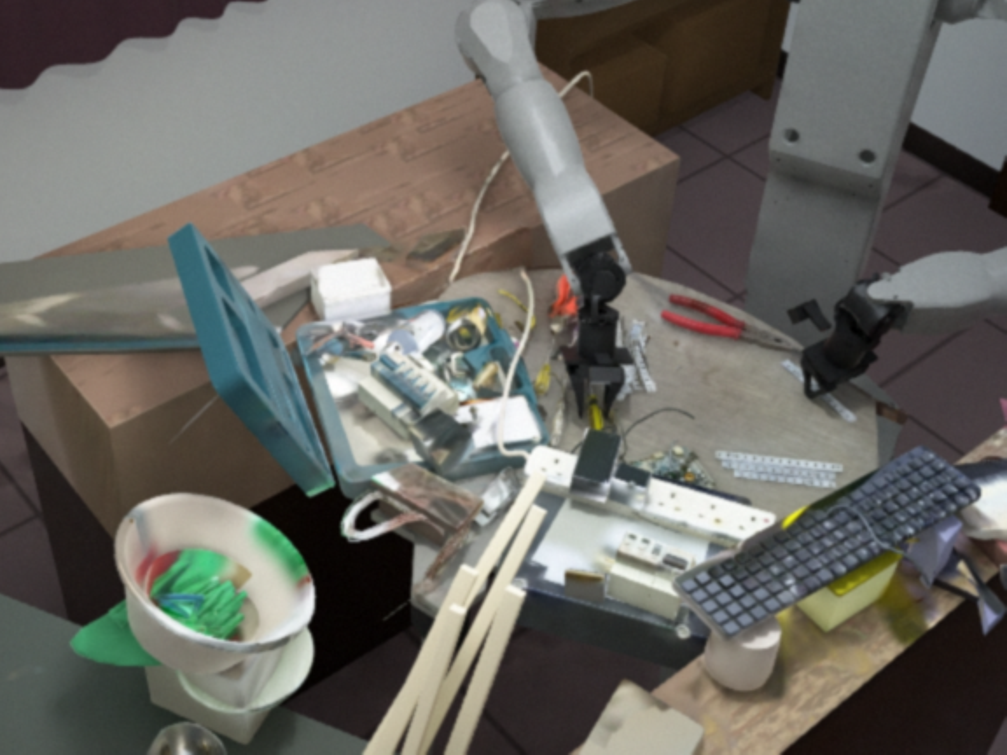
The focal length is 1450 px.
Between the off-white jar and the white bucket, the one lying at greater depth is the white bucket.
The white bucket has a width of 0.25 meters.
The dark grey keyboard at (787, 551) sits 1.74 meters from the camera.
